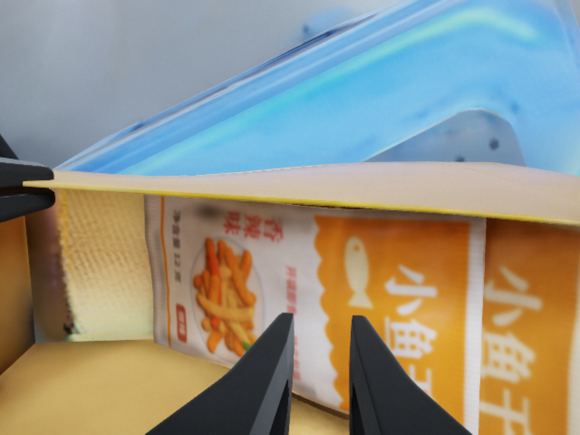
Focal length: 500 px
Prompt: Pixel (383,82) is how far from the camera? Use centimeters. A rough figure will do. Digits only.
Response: 19

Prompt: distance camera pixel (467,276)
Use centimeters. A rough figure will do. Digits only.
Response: 12

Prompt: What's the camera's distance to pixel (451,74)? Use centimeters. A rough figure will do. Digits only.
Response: 19

